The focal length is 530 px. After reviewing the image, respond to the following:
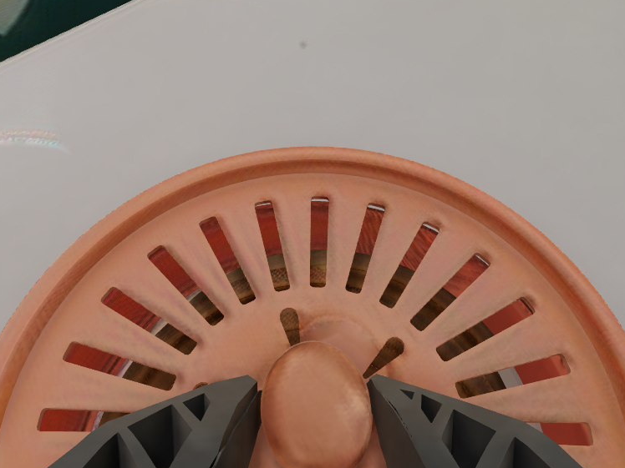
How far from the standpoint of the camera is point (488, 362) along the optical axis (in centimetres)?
13.3

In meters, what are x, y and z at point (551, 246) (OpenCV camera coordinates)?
(0.065, 0.003, 0.144)

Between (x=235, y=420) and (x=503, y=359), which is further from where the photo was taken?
(x=503, y=359)

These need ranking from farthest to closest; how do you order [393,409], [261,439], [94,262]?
[94,262] > [261,439] > [393,409]

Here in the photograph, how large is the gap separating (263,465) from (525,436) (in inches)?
2.50

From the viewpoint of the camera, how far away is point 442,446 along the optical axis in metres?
0.078

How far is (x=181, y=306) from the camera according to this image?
5.54 inches

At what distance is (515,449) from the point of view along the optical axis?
0.081 metres

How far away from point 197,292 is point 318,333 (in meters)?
0.073

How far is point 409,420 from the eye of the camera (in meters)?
0.089

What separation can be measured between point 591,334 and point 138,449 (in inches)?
4.45

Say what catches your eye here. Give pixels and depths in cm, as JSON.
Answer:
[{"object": "pink slotted lid", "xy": [30, 368], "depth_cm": 13.3}]

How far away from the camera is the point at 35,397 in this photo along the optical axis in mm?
129

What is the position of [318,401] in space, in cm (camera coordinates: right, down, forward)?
(0.1, 3.5, 11.1)

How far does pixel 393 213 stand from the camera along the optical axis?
155 mm

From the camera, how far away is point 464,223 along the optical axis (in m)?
0.153

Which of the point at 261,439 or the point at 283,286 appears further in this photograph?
the point at 283,286
